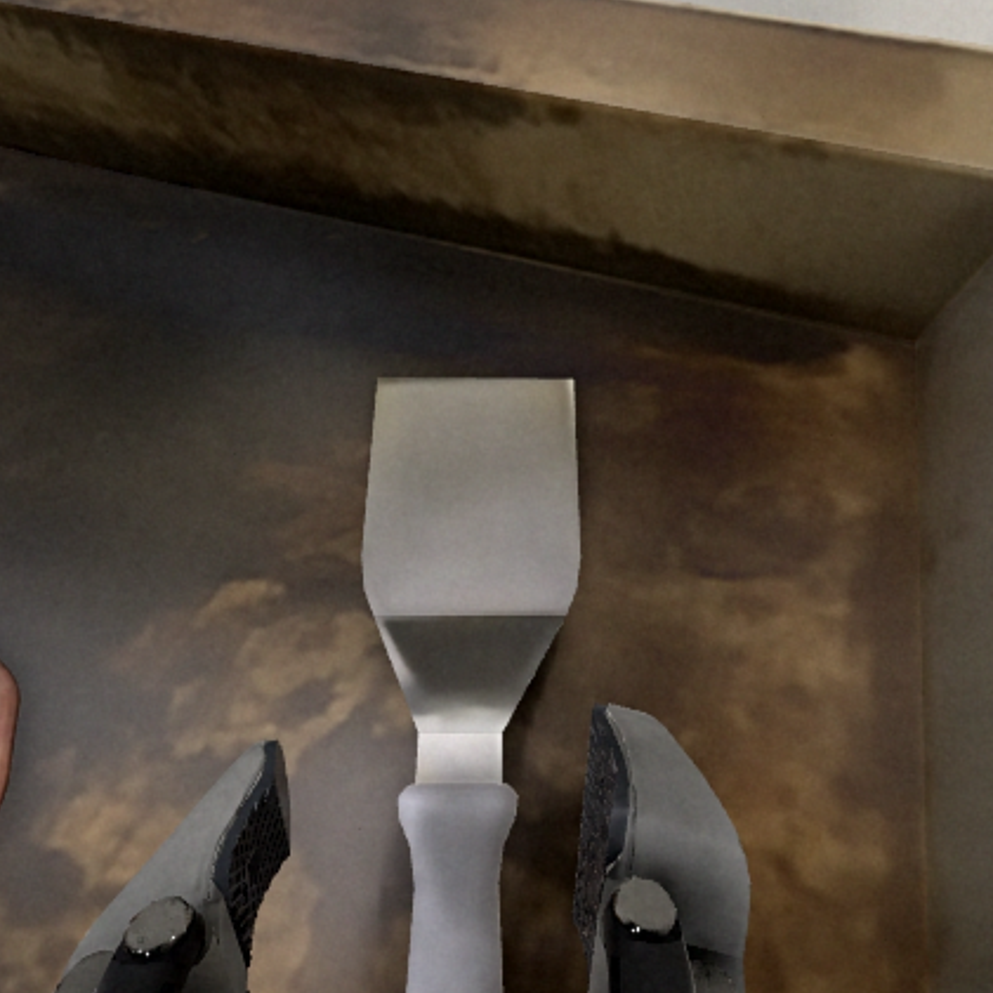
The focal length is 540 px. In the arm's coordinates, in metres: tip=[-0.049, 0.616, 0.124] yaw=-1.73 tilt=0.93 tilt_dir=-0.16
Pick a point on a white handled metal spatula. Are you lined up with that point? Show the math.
White handled metal spatula: at (437, 465)
Going straight down, the gripper lands at: (455, 769)
Gap right in the image: about -0.016 m
Gap up in the image: about 0.143 m
Image right, in the arm's axes = (cos(yaw), sin(yaw)) = (cos(-1.73), sin(-1.73)) = (-0.159, -0.987)
Image up, in the arm's axes = (-sin(yaw), cos(yaw)) = (0.987, -0.159)
Move = gap right * image right + gap up * image up = -0.016 * (-0.159, -0.987) + 0.143 * (0.987, -0.159) = (0.144, -0.007) m
Goal = tip + move = (-0.049, 0.616) + (0.144, -0.007) = (0.095, 0.609) m
Length of the move = sqrt(0.144^2 + (-0.007)^2) = 0.144 m
Lined up (within 0.02 m)? 0.144 >= 0.02, so no
